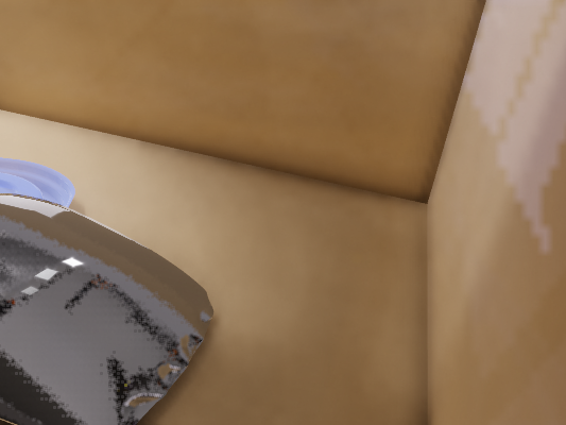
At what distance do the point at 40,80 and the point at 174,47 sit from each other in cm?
9.0

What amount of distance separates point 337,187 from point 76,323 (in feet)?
0.513

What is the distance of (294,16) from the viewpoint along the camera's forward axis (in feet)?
0.714

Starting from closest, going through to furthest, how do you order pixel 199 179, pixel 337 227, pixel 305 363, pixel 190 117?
1. pixel 305 363
2. pixel 337 227
3. pixel 199 179
4. pixel 190 117

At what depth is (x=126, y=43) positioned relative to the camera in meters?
0.246

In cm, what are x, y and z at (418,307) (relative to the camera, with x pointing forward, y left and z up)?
(15.6, -4.6, -3.2)

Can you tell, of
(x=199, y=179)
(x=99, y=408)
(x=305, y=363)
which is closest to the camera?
(x=99, y=408)

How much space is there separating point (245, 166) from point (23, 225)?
13.3 centimetres

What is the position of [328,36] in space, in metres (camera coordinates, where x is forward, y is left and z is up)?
(0.217, -0.021, 0.082)

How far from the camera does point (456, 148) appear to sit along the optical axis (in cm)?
17.9

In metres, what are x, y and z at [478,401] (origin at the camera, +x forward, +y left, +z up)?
(0.078, -0.033, -0.032)

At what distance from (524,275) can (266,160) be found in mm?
190

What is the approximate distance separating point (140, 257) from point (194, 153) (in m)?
0.128

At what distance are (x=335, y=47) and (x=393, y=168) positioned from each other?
6.5 cm

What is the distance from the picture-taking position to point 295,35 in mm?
221

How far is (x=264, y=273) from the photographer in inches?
6.41

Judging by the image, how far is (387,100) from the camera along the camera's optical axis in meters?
0.221

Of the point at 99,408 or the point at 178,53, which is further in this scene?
the point at 178,53

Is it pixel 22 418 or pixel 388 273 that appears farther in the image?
pixel 388 273

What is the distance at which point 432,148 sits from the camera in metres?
0.224

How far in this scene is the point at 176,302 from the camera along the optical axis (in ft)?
0.432

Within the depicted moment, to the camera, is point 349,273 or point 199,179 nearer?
point 349,273

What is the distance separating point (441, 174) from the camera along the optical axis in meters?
0.207
